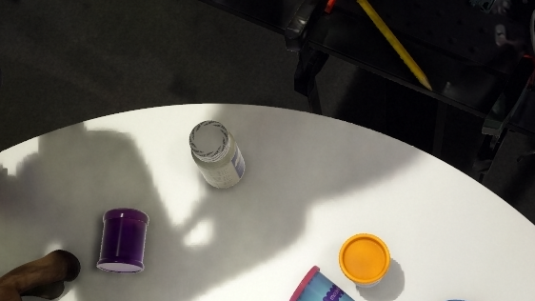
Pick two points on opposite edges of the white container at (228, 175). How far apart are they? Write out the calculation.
Real size ≈ 4.5 cm
Edges: (201, 172), (240, 152)
Size in pixels = √((240 − 201)² + (172 − 152)²) = 44 px
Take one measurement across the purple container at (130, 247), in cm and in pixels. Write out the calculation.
Real size ≈ 4.2 cm
Edges: (102, 244), (144, 247)
Size in pixels = √((144 − 102)² + (247 − 244)²) = 42 px
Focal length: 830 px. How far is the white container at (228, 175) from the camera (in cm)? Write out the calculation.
Depth = focal length × real size ÷ size in pixels = 830 × 4.5 ÷ 44 = 84.9 cm
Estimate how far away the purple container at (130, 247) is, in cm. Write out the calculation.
Depth = focal length × real size ÷ size in pixels = 830 × 4.2 ÷ 42 = 83.0 cm
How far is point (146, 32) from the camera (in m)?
1.773
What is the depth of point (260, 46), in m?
1.755
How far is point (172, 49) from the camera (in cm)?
176.0
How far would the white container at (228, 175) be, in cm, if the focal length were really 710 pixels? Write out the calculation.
Depth = focal length × real size ÷ size in pixels = 710 × 4.5 ÷ 44 = 72.6 cm
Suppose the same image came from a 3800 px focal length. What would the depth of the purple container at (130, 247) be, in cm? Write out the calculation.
Depth = focal length × real size ÷ size in pixels = 3800 × 4.2 ÷ 42 = 380.0 cm
